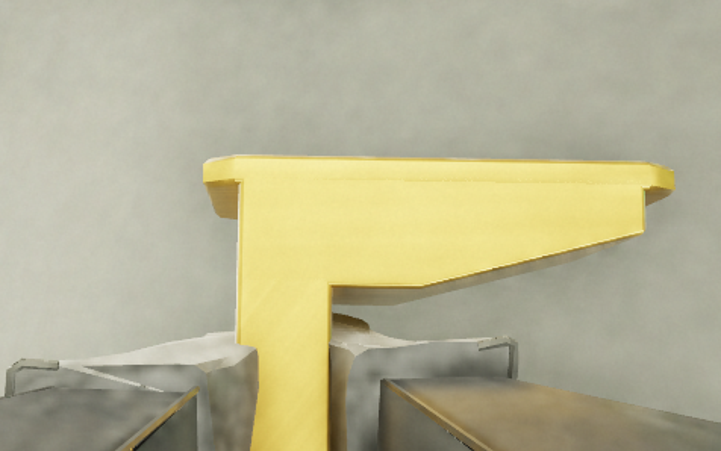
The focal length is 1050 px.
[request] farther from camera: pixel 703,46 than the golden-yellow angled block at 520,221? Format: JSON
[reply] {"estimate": true}
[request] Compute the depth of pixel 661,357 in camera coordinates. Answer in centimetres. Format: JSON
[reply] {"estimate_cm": 11.1}
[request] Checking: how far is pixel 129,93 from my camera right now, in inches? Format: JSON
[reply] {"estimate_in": 5.8}
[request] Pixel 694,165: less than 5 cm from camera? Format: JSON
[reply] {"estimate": false}
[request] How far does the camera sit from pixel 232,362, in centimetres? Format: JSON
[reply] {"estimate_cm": 6.4}
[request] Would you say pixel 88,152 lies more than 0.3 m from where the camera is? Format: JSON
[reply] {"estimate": false}
